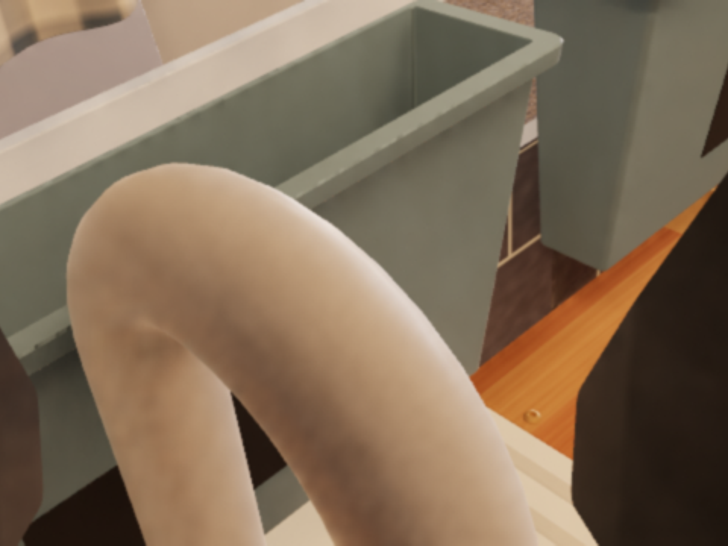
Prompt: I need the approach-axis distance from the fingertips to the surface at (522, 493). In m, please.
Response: 0.030 m or so.

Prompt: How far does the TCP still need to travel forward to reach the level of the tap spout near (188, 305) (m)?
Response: 0.038 m more.

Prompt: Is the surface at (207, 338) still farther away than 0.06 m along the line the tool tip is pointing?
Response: No.

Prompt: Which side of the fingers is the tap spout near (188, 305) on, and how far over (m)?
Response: I'd say 0.016 m left.

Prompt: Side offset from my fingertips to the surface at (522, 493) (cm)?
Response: That's 2.9 cm right.

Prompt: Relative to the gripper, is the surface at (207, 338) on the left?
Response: Yes.

